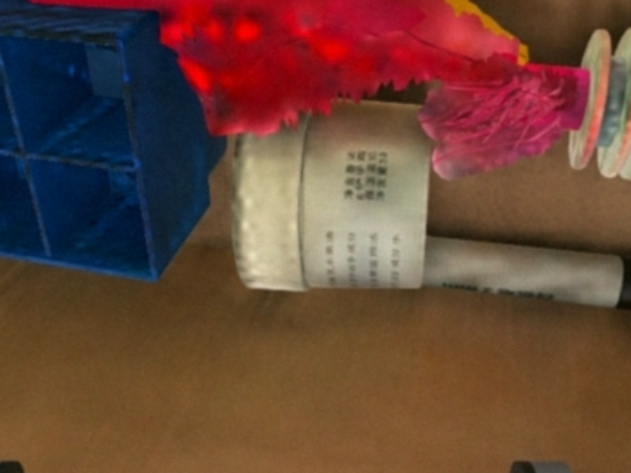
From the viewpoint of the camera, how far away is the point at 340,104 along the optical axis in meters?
0.193

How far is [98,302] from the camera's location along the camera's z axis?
22.3 cm

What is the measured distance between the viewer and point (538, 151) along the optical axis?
0.180m

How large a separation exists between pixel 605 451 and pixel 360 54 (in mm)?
108

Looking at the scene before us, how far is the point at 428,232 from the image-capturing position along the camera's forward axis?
0.771 ft

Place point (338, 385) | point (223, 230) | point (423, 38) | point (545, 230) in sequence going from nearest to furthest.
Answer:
1. point (423, 38)
2. point (338, 385)
3. point (545, 230)
4. point (223, 230)

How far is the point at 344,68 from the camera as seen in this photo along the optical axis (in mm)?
172

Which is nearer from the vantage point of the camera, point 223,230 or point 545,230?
point 545,230

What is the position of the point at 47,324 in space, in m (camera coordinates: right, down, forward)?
(-0.076, 0.025, 0.214)

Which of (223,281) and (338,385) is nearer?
(338,385)

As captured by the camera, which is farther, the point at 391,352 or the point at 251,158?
the point at 391,352

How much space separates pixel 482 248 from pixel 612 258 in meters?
0.037

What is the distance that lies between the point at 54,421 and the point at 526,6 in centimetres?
15.8

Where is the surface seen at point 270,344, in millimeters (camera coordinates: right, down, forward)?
(-12, 30, 206)

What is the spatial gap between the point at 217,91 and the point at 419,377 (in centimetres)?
8.9

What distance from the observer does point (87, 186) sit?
0.211m

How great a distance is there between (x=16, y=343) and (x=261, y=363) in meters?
0.068

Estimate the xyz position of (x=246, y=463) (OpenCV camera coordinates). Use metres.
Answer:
(-0.016, 0.052, 0.170)

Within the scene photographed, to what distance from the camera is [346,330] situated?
21.3cm

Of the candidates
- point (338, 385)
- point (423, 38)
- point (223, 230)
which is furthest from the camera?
point (223, 230)

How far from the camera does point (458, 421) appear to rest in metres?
0.183

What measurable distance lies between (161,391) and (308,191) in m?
0.063

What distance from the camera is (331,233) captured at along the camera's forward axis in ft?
0.600
